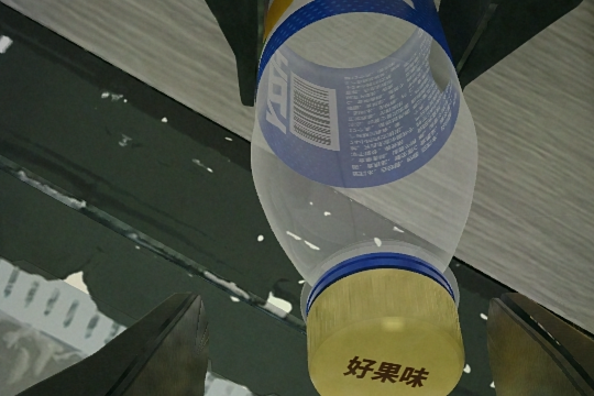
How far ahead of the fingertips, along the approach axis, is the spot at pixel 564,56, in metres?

0.190 metres

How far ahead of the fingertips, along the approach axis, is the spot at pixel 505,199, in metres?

0.158 metres

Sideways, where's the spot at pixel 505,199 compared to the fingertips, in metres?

0.081 metres right

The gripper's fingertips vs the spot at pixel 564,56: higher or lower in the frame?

lower

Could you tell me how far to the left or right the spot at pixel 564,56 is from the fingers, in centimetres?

10.3 centimetres right

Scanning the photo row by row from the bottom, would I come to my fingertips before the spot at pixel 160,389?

no

